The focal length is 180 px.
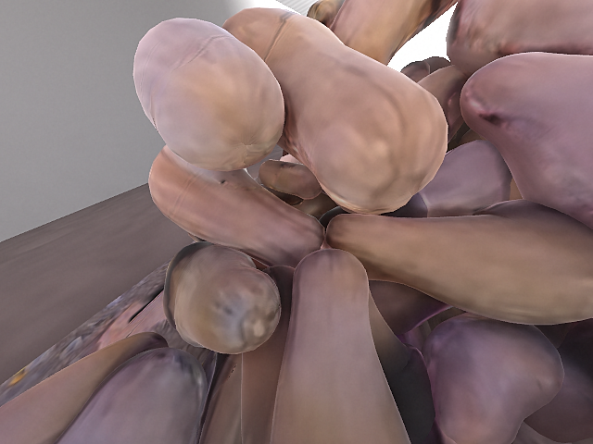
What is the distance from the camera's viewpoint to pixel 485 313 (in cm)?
19.3

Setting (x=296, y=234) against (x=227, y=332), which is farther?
(x=296, y=234)

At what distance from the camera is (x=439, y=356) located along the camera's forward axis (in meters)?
0.194

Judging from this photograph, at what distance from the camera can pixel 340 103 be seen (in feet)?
0.417

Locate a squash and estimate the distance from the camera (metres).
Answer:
(331, 410), 0.137 metres

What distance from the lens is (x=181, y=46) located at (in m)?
0.130

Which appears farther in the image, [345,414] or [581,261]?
[581,261]

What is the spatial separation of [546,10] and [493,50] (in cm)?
4.7

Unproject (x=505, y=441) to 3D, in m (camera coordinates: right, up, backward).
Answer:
(0.175, -0.184, -0.147)

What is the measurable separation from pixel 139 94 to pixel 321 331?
265 mm

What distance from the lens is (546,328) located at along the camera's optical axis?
208mm

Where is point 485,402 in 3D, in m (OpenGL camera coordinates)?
(0.166, -0.159, -0.155)

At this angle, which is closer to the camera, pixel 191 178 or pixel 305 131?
pixel 305 131

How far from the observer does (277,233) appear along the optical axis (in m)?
0.262

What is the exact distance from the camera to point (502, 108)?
20.3 centimetres

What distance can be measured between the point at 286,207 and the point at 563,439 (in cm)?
34.7

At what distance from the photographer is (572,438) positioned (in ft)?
0.487

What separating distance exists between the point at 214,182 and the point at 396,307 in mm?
311
